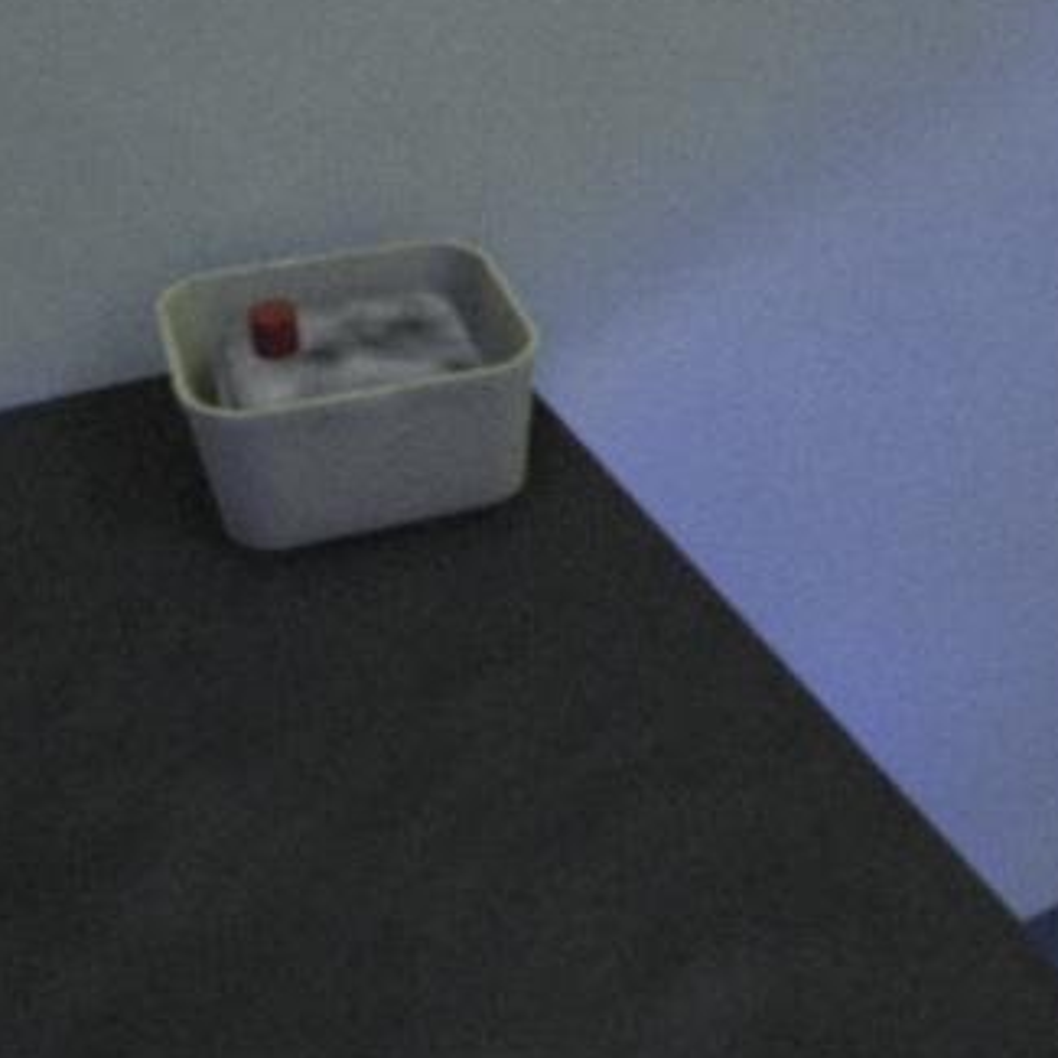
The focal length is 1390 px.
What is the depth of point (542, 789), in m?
0.370
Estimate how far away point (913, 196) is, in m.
0.665
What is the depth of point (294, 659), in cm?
40.6
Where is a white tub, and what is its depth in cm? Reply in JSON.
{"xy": [454, 457], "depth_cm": 44.1}
